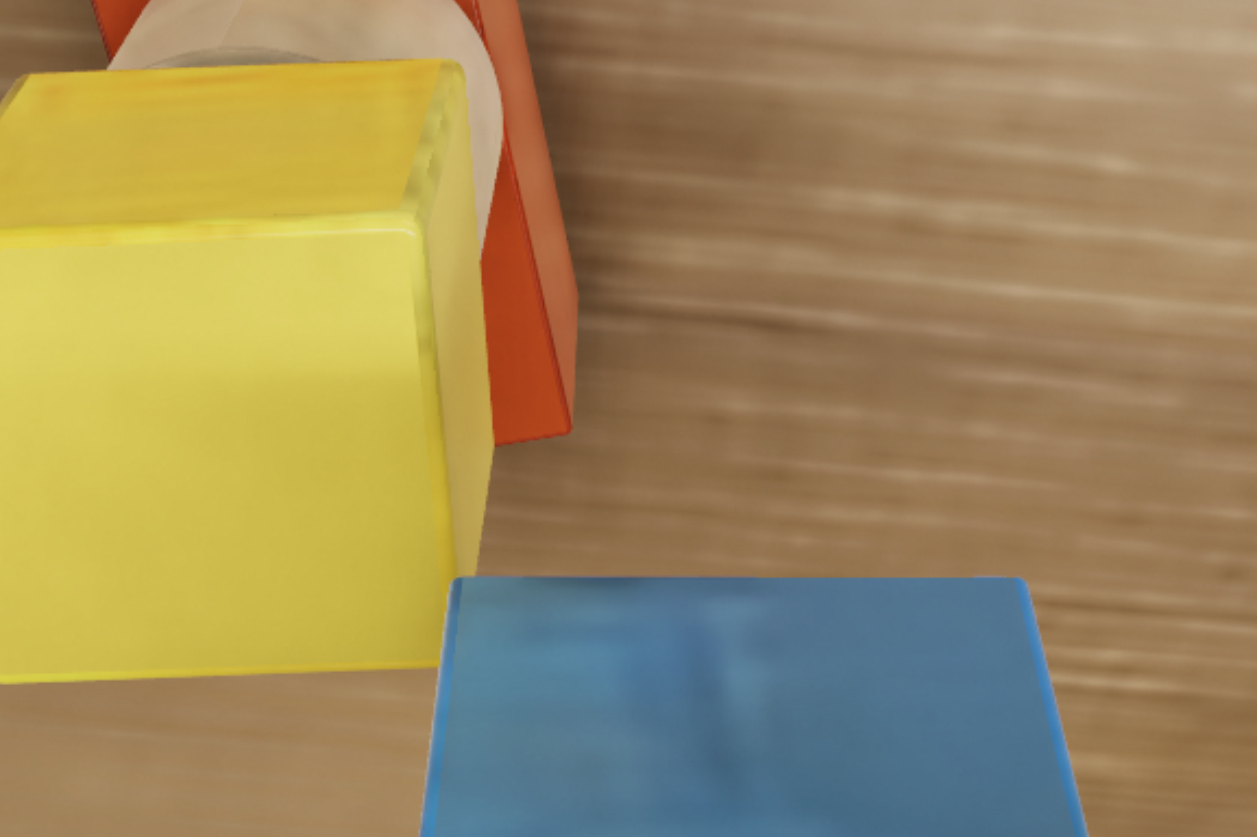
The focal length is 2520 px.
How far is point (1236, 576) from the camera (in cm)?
25.1
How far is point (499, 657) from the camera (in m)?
0.123
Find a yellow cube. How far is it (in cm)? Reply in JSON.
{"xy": [247, 288], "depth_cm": 14.0}
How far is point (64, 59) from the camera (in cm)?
22.5
